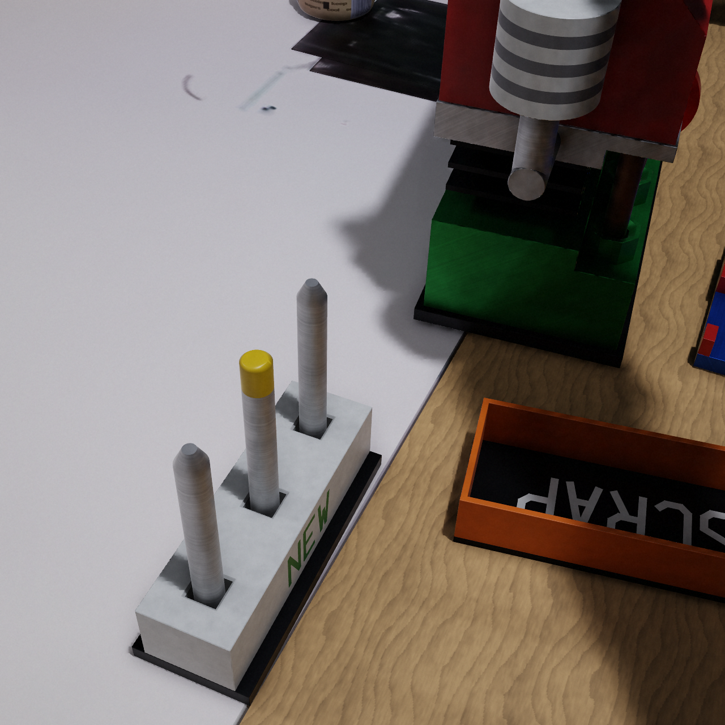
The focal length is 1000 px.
depth to the straight rod at [618, 204] (meters) = 0.48
the scrap tray at [604, 521] camera range (meters) = 0.44
range the scrap tray at [604, 521] to the engine at [512, 203] (meters) = 0.17
distance camera to the engine at [512, 203] (meters) = 0.51
